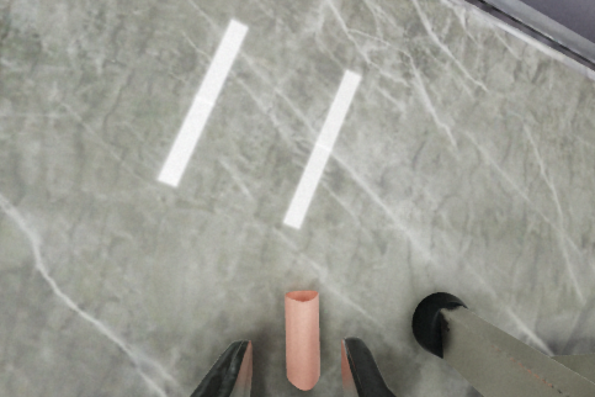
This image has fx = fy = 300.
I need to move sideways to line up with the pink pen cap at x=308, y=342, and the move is 0.3 centimetres right.
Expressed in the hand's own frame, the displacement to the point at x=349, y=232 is 2.0 centimetres right, 4.4 centimetres up and 2.7 centimetres forward.
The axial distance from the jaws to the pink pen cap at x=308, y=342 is 1.1 centimetres.
